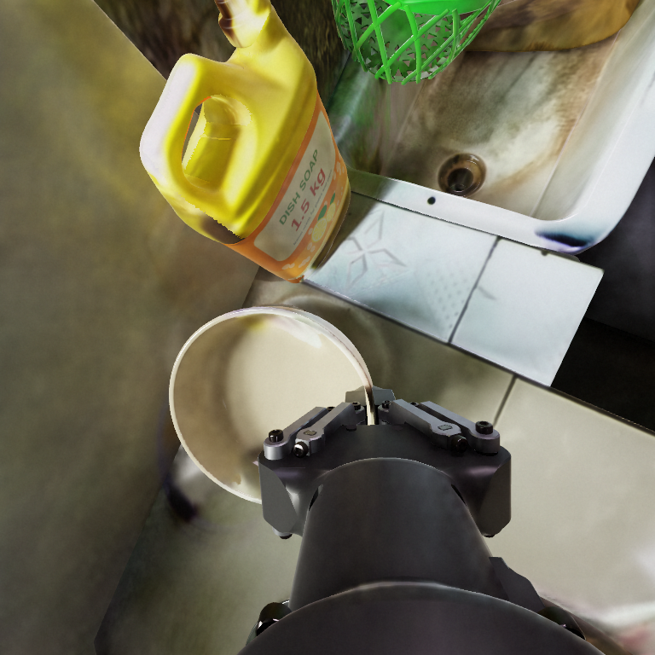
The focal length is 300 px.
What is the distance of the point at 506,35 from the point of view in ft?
1.554

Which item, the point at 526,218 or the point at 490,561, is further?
the point at 526,218

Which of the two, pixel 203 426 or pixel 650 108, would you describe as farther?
pixel 650 108

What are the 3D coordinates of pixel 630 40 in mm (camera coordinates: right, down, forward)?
(412, -390, 413)

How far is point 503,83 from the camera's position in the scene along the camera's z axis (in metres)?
0.490

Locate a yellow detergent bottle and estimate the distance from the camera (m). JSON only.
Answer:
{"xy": [271, 153], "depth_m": 0.218}

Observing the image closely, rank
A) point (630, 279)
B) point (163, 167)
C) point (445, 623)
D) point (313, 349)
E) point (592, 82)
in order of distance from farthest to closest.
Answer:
point (630, 279) > point (592, 82) > point (313, 349) > point (163, 167) > point (445, 623)

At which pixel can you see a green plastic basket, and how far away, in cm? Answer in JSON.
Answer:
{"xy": [407, 31], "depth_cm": 28.1}

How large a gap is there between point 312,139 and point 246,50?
0.231 ft

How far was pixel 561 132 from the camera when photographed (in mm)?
460

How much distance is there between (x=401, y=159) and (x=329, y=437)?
538 millimetres

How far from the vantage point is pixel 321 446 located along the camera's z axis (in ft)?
0.385

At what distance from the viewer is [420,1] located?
0.643 ft

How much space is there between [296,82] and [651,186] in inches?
31.90

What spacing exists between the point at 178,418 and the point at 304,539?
0.190m

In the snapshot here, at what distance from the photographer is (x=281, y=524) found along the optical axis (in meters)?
0.107

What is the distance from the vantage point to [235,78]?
194mm

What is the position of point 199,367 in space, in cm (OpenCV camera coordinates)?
(-10.4, 3.2, 24.8)

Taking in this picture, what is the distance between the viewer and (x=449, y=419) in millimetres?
124
